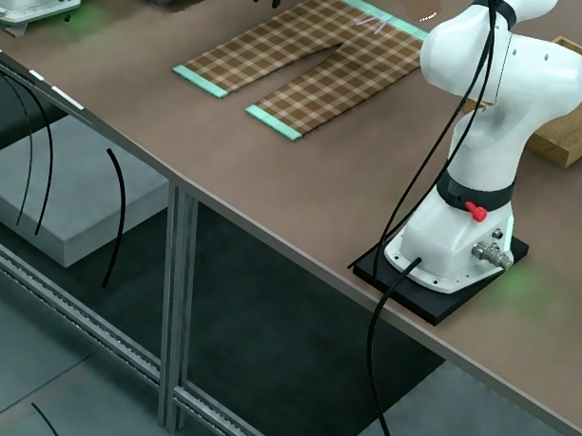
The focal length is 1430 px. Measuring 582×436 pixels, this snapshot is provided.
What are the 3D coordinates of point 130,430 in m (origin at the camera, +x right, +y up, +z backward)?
(-0.332, -0.441, -2.967)

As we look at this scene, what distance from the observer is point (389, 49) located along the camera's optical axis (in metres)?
2.840

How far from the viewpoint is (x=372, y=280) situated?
2.293 metres

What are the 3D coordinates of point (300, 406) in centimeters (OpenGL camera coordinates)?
(1.9, -40.4, -306.4)

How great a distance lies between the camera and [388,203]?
97.17 inches

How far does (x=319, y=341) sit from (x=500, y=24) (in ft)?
4.090

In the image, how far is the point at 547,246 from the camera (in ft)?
7.933

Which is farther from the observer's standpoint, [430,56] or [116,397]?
[116,397]

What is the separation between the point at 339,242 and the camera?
2.376 metres

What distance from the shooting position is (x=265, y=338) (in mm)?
3213

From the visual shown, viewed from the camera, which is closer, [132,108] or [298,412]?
[132,108]

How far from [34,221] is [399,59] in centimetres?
99.7

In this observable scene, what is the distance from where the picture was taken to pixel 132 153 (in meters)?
2.553

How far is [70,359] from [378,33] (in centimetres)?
97.0

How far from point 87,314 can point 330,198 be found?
2.593ft

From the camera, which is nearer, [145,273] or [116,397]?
[116,397]

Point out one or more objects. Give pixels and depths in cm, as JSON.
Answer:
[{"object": "trousers", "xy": [390, 55], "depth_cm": 282.4}]

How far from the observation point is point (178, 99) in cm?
265.0
